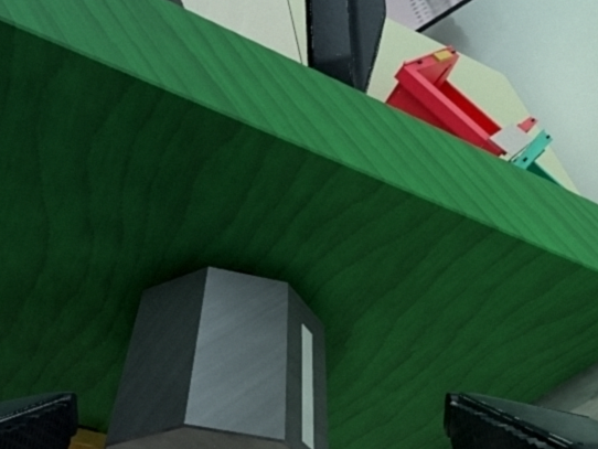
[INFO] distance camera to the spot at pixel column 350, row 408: 12 cm
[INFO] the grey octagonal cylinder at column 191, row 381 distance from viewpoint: 7 cm
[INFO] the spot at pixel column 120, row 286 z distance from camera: 9 cm
